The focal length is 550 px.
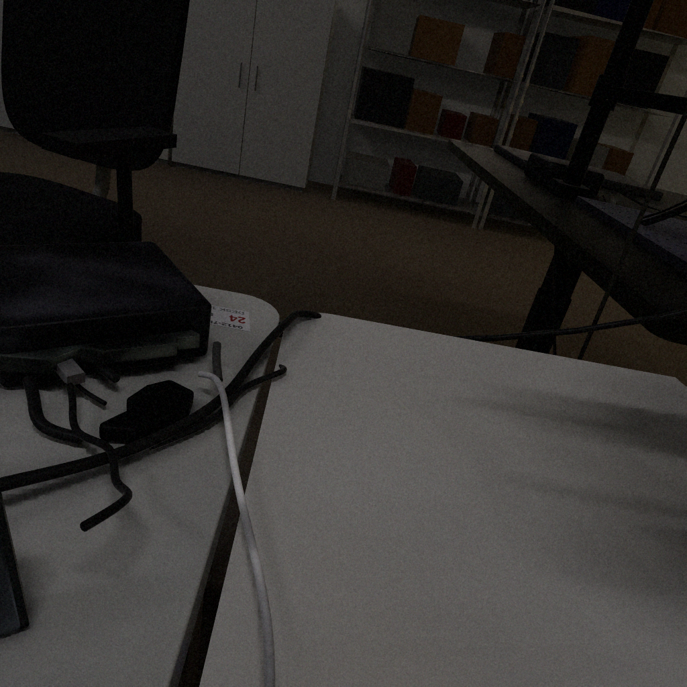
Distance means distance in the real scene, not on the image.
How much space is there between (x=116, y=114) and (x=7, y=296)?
1.092m

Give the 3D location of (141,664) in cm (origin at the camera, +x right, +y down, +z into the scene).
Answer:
(-6.5, 10.4, 17.7)

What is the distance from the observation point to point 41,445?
25.2cm

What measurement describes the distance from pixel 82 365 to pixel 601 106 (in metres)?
0.951

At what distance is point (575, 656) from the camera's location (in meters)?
0.211

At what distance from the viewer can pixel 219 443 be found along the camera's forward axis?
277 millimetres

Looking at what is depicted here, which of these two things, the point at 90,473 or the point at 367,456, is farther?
the point at 367,456

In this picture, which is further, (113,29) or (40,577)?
(113,29)

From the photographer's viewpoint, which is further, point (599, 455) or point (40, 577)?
point (599, 455)

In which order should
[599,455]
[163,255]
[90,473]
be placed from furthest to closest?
1. [163,255]
2. [599,455]
3. [90,473]

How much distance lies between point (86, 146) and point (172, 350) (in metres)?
0.727

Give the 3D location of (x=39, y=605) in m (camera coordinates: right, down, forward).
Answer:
(-0.104, 0.090, 0.187)

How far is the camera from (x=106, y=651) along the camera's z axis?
0.178 m

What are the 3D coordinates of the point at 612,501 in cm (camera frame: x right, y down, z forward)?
(14.7, 8.6, 29.9)

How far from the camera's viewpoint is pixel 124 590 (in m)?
0.198

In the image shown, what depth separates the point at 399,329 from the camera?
438 millimetres

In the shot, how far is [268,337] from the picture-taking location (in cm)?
35.5

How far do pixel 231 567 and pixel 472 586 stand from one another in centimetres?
10.1

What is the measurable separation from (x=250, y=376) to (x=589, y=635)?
217 mm

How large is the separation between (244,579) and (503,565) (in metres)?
0.114

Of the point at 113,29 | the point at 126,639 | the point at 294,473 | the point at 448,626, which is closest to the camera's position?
the point at 126,639

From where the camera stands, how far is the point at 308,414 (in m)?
0.314

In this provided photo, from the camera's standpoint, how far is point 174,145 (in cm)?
108.7
